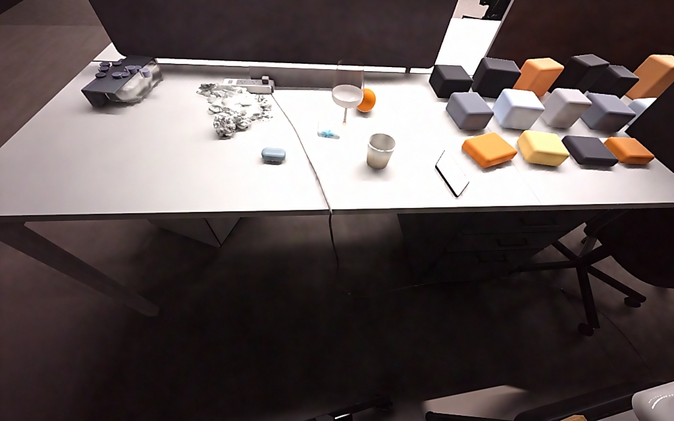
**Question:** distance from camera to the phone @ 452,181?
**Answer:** 69.1 centimetres

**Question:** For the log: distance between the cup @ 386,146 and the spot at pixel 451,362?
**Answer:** 99.8 centimetres

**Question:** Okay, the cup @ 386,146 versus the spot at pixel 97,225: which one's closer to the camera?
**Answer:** the cup @ 386,146

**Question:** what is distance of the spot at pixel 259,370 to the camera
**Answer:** 104.6 centimetres

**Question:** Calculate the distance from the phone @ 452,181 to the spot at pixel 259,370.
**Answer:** 103.1 centimetres

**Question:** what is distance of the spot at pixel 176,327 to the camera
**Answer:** 111.8 centimetres

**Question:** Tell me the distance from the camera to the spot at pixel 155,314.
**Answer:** 112.9 centimetres

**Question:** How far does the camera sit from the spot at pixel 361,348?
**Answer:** 112.0 centimetres

